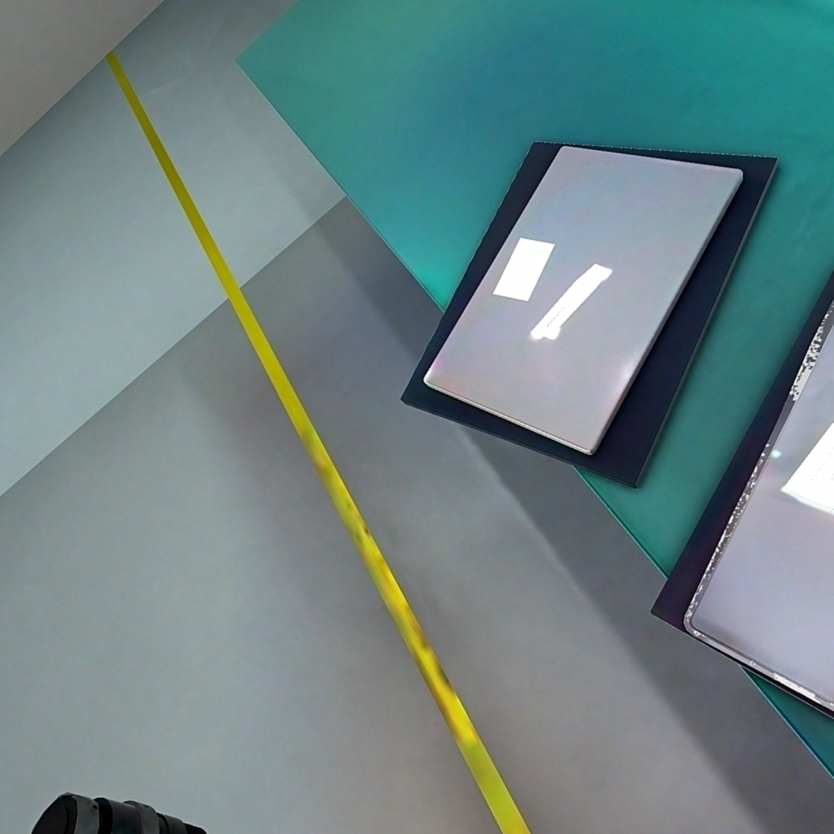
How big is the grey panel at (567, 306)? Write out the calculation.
Real span ≈ 37.0 cm
Edges: (506, 420), (649, 157)
Span in the image = √((649 - 506)² + (420 - 157)²) = 299 px
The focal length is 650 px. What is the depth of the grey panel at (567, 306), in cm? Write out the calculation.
Distance = focal length × real span / span in the image = 650 × 37.0 / 299 = 80.4 cm
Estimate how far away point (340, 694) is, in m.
1.528
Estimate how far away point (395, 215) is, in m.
0.987
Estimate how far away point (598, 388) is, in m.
0.701
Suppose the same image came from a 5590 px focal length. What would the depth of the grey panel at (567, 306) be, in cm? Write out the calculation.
Distance = focal length × real span / span in the image = 5590 × 37.0 / 299 = 691.7 cm
